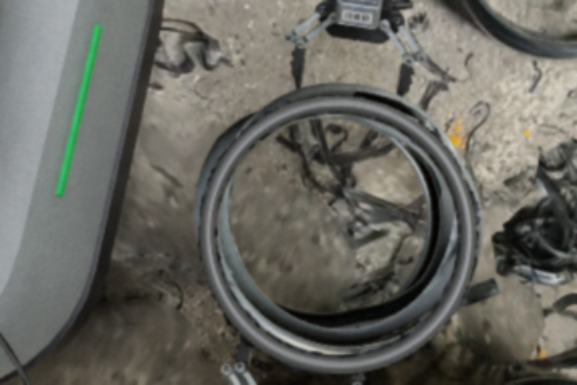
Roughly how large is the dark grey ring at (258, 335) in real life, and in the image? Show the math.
Actual size ≈ 25.0 cm
Edges: (324, 373), (352, 96)
Size in pixels = sqrt((352 - 324)^2 + (373 - 96)^2) = 278 px
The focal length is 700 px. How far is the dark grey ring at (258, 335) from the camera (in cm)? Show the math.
Depth = focal length * actual size / size in pixels = 700 * 25.0 / 278 = 62.9 cm
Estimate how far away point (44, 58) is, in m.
0.596
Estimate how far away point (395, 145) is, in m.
0.822
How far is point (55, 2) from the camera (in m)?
0.604
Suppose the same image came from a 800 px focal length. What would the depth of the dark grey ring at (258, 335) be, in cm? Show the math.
Depth = focal length * actual size / size in pixels = 800 * 25.0 / 278 = 71.9 cm
